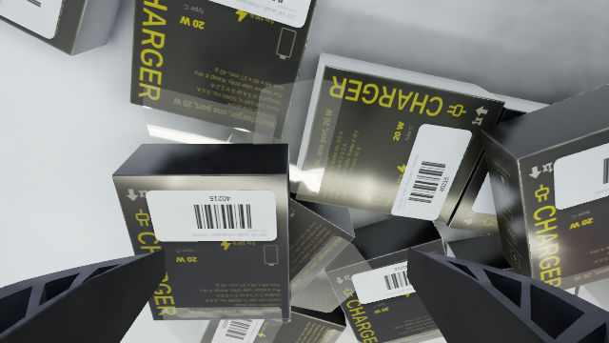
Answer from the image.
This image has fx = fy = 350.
How far is it from the fingertips to the black box at 355,163?
1: 69.7 cm
2: 15.6 cm
3: 7.4 cm
4: 33.0 cm
3: 7.4 cm

Is the spot at pixel 434,179 less than 20 cm from the gripper's fingertips?
1: Yes
2: No
1: Yes

Left or right: which way must the jaws travel to line up with the spot at pixel 343,112?
1: left
2: right
2: right

Would the hand remain short of the spot at pixel 136,166 following a 6 cm forward move along its axis?
1: Yes
2: No
2: No

For a straight-on approach to the spot at pixel 136,166, what lateral and vertical repositioning does the gripper need first?
1: left 6.7 cm; up 2.4 cm
2: right 6.7 cm; down 2.4 cm
3: right 6.7 cm; up 2.4 cm
4: left 6.7 cm; down 2.4 cm
1: left 6.7 cm; up 2.4 cm

